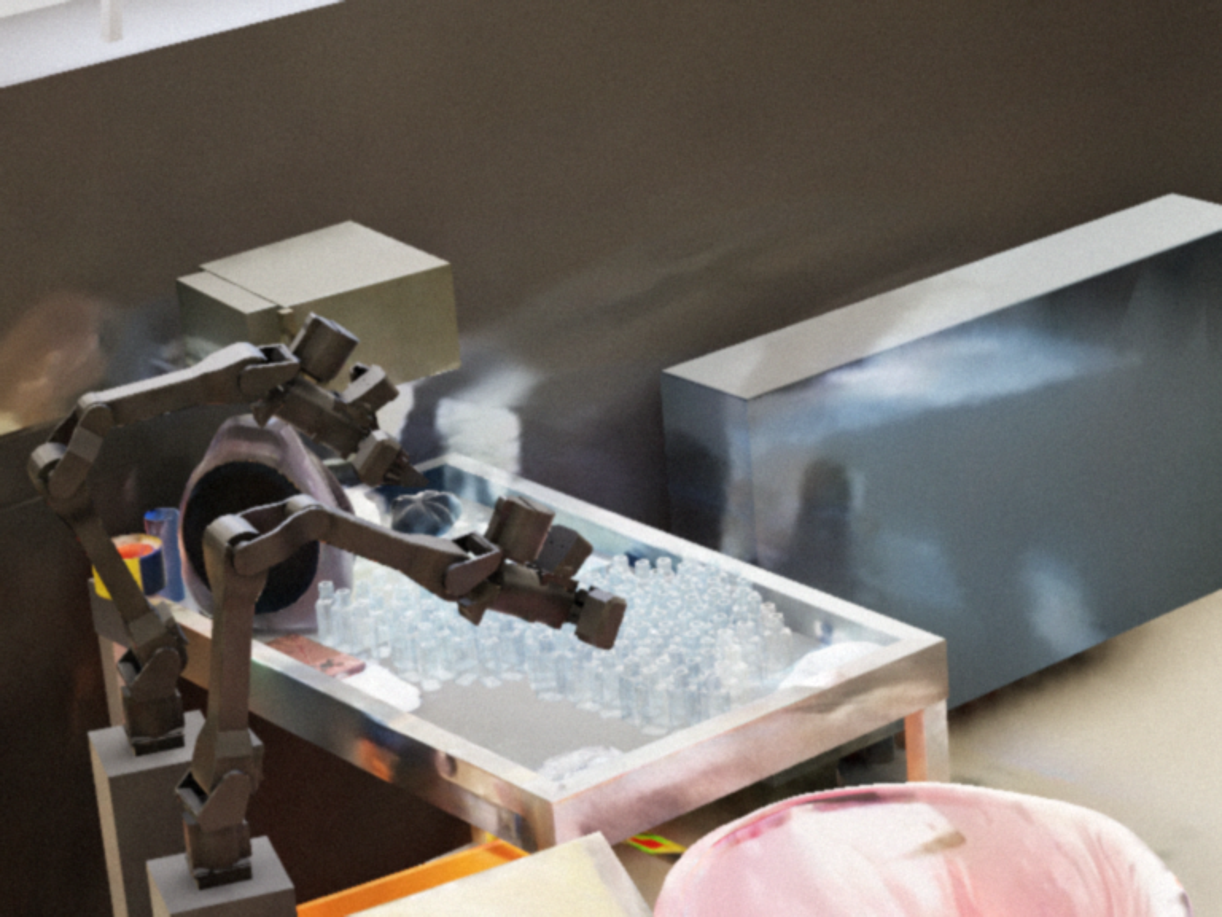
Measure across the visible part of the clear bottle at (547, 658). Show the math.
Actual span ≈ 8.2 cm
Endpoints: (545, 633), (551, 700)
Span in the image = √((551 - 545)² + (700 - 633)²) = 67 px
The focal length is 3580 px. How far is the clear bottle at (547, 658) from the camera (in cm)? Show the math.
Distance from the camera = focal length · actual span / span in the image = 3580 · 8.2 / 67 = 438.1 cm
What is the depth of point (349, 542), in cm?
392.6
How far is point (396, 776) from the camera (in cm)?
423.6
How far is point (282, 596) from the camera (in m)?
4.593
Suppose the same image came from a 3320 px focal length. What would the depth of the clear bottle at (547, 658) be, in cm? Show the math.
Distance from the camera = focal length · actual span / span in the image = 3320 · 8.2 / 67 = 406.3 cm
